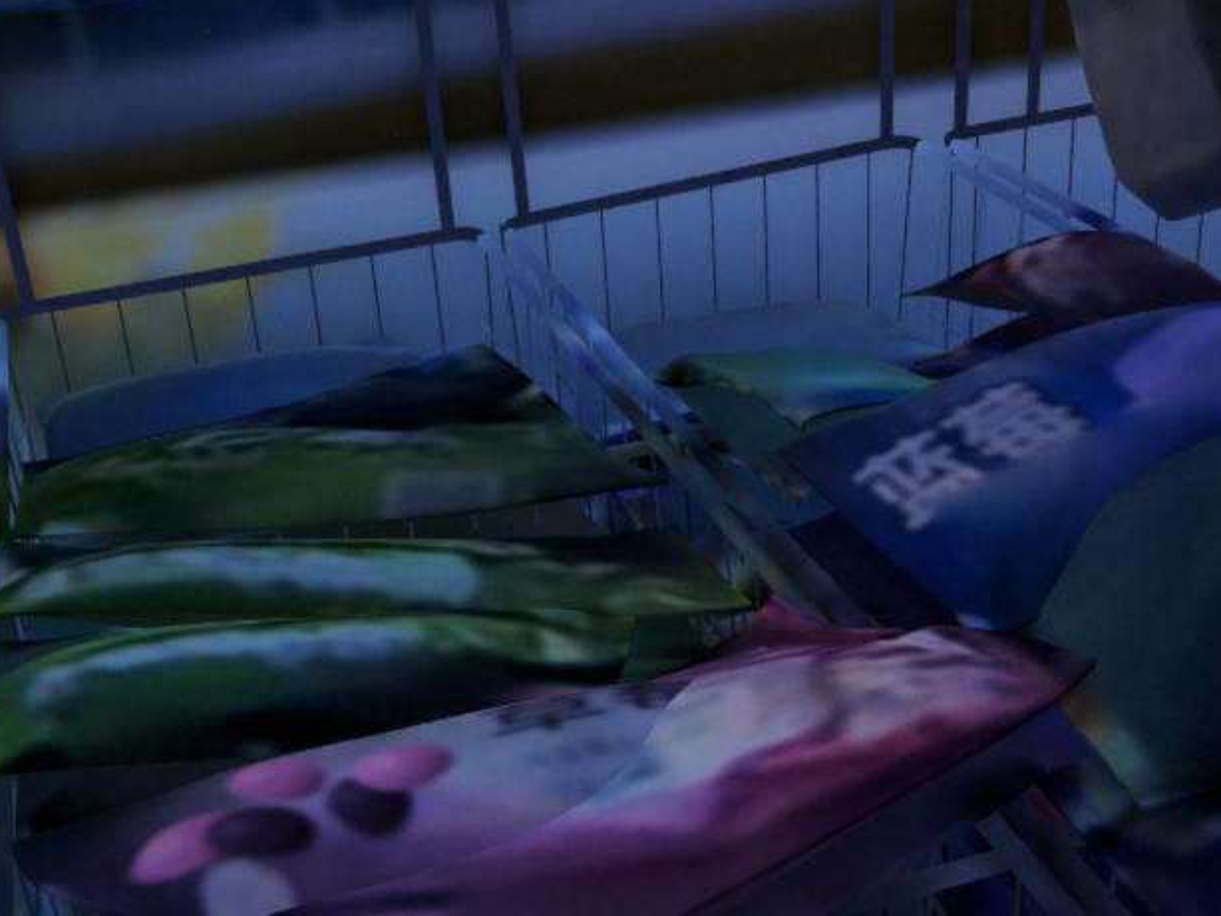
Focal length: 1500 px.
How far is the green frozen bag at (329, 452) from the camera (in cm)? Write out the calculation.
Actual size: about 15.6 cm
Opposite edges: (17, 501), (568, 415)
Size in the image = sqrt((568 - 17)^2 + (501 - 415)^2) = 558 px
Distance = focal length * actual size / size in the image = 1500 * 15.6 / 558 = 41.9 cm
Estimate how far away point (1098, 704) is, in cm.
28.0
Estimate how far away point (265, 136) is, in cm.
55.0
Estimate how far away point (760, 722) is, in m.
0.257
